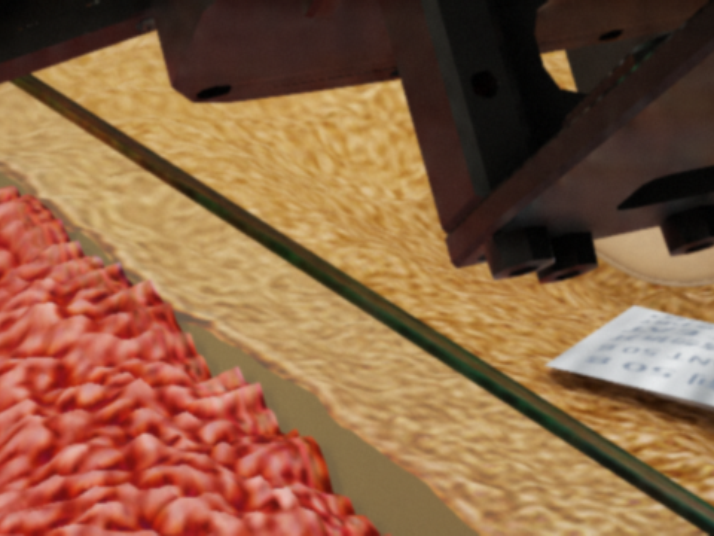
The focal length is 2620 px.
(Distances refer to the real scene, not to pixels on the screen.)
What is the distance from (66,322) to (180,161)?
0.13 m

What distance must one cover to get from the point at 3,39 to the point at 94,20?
1.1 cm

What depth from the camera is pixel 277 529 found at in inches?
27.53

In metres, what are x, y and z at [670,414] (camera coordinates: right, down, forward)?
(0.091, 0.043, 0.760)

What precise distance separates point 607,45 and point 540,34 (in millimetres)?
112

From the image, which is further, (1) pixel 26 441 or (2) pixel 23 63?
(1) pixel 26 441

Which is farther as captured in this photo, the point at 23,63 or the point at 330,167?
the point at 330,167

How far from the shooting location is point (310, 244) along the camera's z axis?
0.86 metres

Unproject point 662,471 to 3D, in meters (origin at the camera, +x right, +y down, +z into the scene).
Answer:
(0.084, 0.056, 0.716)

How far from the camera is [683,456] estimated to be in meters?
0.72

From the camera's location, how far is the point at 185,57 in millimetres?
255

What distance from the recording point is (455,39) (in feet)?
0.69

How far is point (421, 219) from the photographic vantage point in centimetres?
94.9

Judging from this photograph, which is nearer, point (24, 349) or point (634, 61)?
point (634, 61)

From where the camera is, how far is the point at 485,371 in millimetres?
664

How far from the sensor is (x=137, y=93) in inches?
37.75

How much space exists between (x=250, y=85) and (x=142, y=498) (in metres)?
0.45
